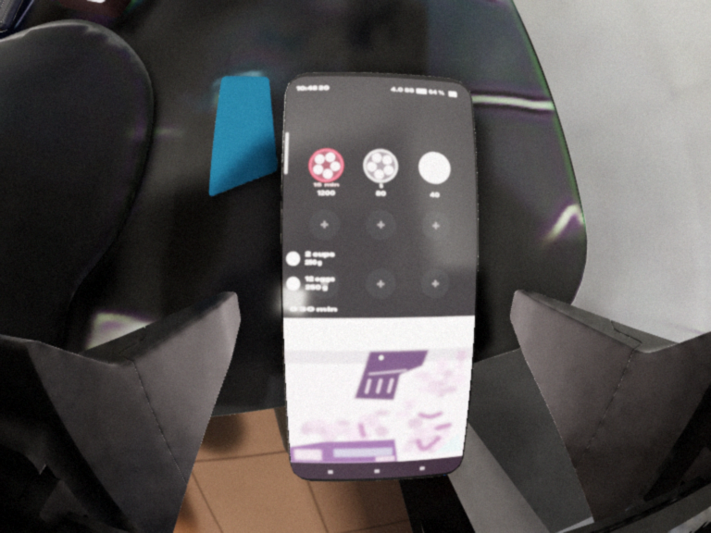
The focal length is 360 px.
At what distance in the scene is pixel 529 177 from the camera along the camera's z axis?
0.452 ft

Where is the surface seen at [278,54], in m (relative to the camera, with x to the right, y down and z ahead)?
(-0.032, -0.088, 0.131)

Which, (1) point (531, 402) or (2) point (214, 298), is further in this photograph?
(1) point (531, 402)

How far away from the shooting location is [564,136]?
5.42 inches

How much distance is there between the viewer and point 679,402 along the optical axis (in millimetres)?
44

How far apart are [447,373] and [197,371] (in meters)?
0.090

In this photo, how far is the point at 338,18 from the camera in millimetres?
132

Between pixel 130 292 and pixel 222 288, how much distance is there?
44mm

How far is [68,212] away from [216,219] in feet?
0.230

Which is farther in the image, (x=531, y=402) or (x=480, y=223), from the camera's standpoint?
(x=531, y=402)

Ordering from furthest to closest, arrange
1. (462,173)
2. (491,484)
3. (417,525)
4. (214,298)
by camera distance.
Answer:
1. (417,525)
2. (491,484)
3. (462,173)
4. (214,298)

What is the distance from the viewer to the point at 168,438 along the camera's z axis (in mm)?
64

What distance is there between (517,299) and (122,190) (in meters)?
0.153

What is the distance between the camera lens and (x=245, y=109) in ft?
0.426

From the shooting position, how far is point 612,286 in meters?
0.521

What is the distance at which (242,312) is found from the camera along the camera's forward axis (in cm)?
13.6

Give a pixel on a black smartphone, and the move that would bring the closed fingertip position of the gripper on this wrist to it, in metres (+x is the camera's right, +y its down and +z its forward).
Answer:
[416, 195], offset (0.014, -0.038, 0.018)

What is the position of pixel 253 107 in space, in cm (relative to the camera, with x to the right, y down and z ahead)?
(-4.0, -6.2, 13.0)
